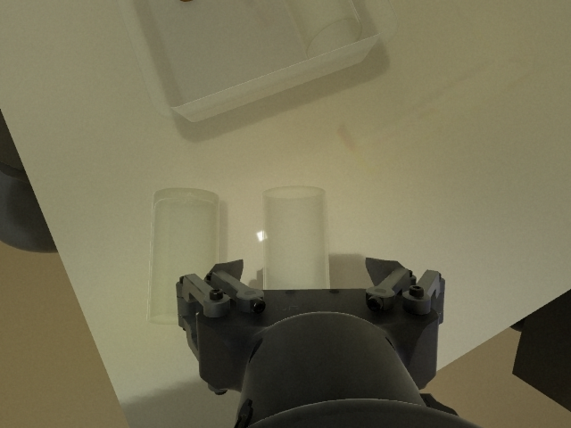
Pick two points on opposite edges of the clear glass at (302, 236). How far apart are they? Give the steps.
Physical size ≈ 5.9 cm
Endpoints: (262, 238), (327, 236)
Size in the image = √((327 − 262)² + (238 − 236)²) = 65 px
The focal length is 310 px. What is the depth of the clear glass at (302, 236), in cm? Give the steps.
Depth = focal length × physical size / size in the image = 310 × 5.9 / 65 = 28.1 cm
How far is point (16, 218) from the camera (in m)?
0.781
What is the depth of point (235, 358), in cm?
10.2
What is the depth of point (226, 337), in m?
0.105
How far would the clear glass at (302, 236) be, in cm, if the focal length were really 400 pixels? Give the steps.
Depth = focal length × physical size / size in the image = 400 × 5.9 / 65 = 36.3 cm
